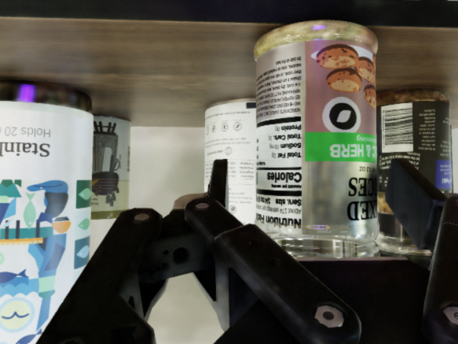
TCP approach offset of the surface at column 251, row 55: 3.9 cm
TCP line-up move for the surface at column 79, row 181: left: 14.2 cm; down: 4.2 cm
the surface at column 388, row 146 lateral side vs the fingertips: right
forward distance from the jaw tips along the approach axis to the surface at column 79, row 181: 7.2 cm
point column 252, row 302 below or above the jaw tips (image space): below
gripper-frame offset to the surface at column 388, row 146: right: 7.1 cm; down: 1.9 cm; forward: 7.9 cm
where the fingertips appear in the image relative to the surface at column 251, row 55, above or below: below
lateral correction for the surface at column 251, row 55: left: 2.4 cm
